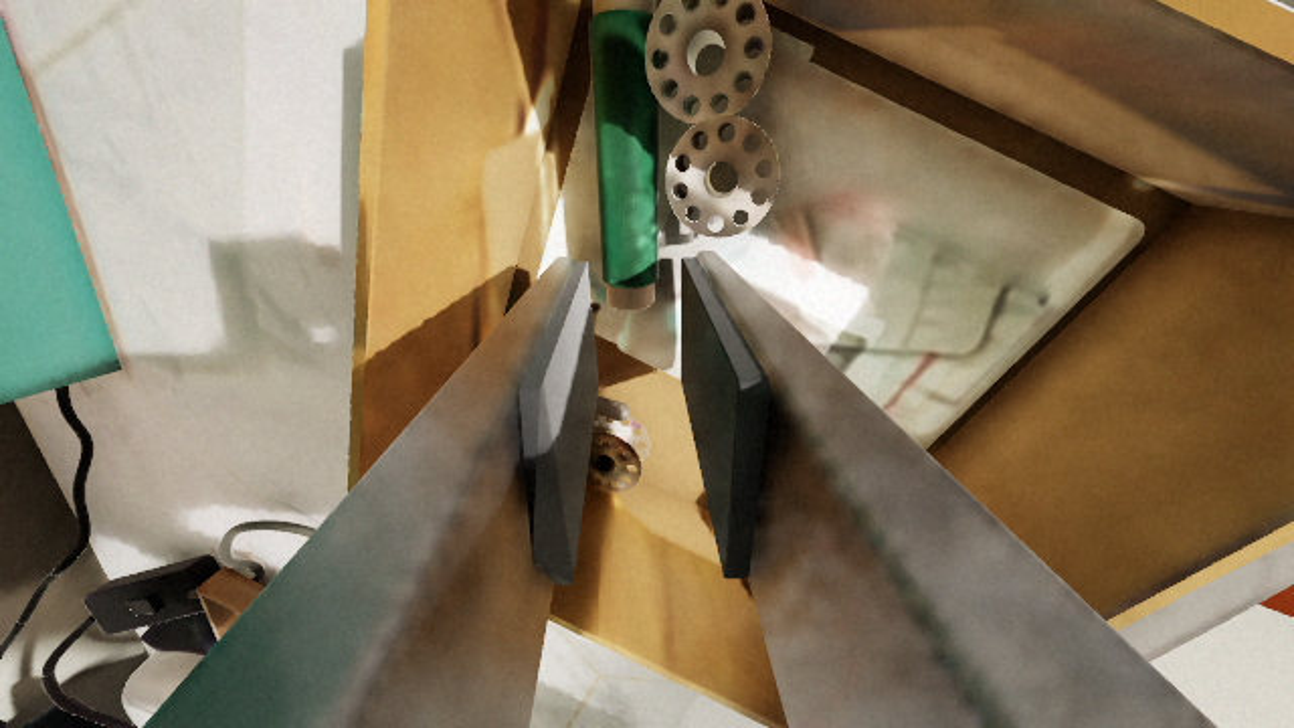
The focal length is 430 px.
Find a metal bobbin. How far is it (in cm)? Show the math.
Position in the image: (743, 67)
Edge pixels: (645, 62), (767, 62)
Apparent size = 767 − 645 = 122 px
Actual size ≈ 2.0 cm
Distance from the camera = focal length × actual size ÷ apparent size = 430 × 2.0 ÷ 122 = 7.0 cm
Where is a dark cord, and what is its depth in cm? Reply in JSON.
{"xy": [229, 561], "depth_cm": 20.0}
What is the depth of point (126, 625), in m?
0.229
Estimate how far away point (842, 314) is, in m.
0.094
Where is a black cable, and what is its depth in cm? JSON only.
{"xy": [45, 581], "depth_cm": 19.0}
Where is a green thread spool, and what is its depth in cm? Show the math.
Position in the image: (631, 263)
Edge pixels: (596, 156), (658, 153)
Apparent size = √((658 − 596)² + (156 − 153)²) = 62 px
Actual size ≈ 1.2 cm
Distance from the camera = focal length × actual size ÷ apparent size = 430 × 1.2 ÷ 62 = 8.3 cm
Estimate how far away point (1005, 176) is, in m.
0.078
